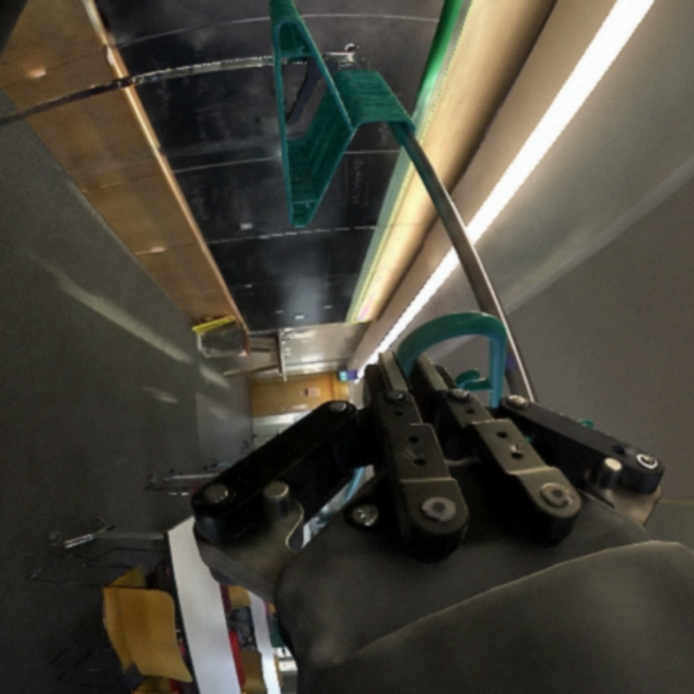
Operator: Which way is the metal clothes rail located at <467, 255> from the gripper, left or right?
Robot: right
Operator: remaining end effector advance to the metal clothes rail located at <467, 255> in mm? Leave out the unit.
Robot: 311
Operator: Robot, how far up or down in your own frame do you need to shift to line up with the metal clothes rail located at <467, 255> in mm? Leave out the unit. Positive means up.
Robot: 9
